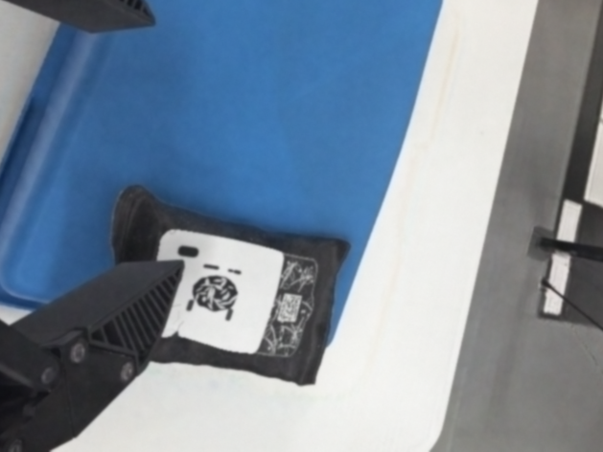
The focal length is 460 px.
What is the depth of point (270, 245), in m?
0.251
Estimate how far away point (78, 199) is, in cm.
22.7
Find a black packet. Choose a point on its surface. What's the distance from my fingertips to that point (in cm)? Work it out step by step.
Where the fingertips would meet: at (160, 146), depth ≈ 19.3 cm
Black packet: at (226, 282), depth ≈ 23.2 cm
Ahead = object depth - fingertip depth = 23.2 - 19.3 = 3.9 cm
Right of the fingertips ≈ 1.9 cm
Down from the fingertips ≈ 6.6 cm
Straight-line distance = √(ahead² + right² + down²) = √(3.9² + 1.9² + 6.6²) = 7.9 cm
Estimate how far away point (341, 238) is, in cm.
28.5
